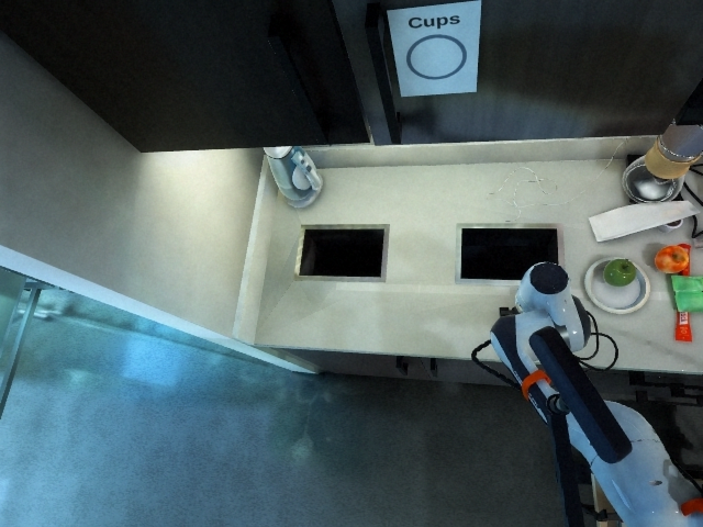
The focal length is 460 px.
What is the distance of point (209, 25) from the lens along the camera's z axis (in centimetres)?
56.7

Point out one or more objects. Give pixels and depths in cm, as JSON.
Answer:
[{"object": "green apple", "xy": [618, 267], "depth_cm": 114.6}, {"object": "round container", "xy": [647, 188], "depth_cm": 117.3}]

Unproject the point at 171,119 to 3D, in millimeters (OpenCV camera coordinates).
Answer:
(-298, -240, 762)

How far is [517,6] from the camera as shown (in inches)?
19.53

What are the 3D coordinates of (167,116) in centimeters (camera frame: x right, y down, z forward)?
(-30.3, -24.2, 75.7)

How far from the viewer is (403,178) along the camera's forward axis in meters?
1.44

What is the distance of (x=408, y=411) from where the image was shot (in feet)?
6.63

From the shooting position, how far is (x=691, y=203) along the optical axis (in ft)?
3.91

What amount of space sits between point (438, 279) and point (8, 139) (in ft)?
3.31

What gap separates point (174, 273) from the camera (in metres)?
1.01

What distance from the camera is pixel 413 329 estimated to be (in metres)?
1.27

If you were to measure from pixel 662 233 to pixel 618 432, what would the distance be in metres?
0.87

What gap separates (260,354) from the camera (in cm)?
155.6

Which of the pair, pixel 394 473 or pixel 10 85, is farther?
pixel 394 473

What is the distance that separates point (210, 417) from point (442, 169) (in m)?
1.61

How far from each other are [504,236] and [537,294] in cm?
51.6

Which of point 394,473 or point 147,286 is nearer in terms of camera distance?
point 147,286

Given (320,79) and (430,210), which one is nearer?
(320,79)
